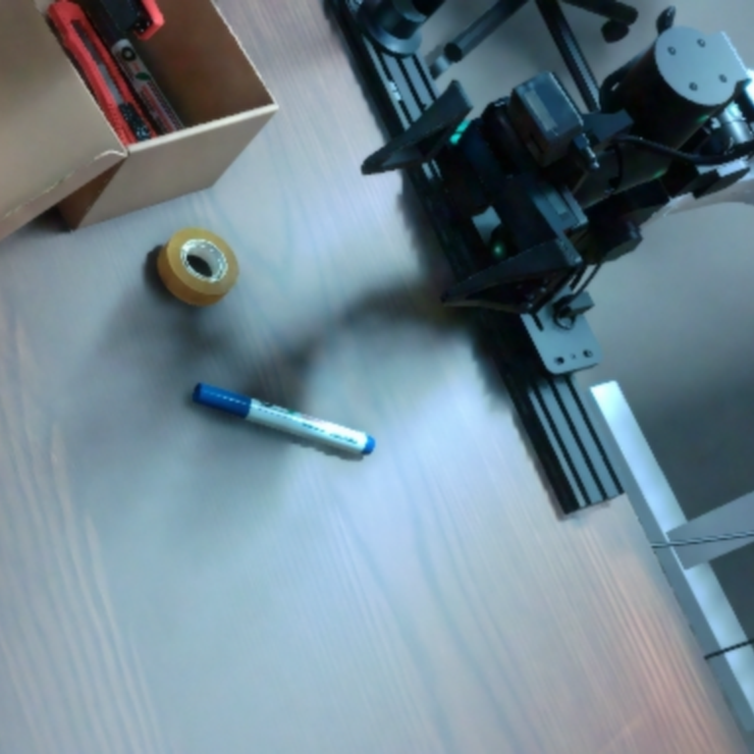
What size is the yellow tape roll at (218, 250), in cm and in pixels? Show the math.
Real span ≈ 5.4 cm
Edge pixels: (170, 239), (225, 294)
Span in the image = sqrt((225 - 170)^2 + (294 - 239)^2) = 78 px
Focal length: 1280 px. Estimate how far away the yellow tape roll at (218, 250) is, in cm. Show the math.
Distance from the camera = focal length * real span / span in the image = 1280 * 5.4 / 78 = 88.6 cm
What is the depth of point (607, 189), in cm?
84.3
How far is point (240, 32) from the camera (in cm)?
105.3
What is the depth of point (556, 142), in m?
0.737
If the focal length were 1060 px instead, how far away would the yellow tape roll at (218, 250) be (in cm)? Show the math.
Distance from the camera = focal length * real span / span in the image = 1060 * 5.4 / 78 = 73.4 cm
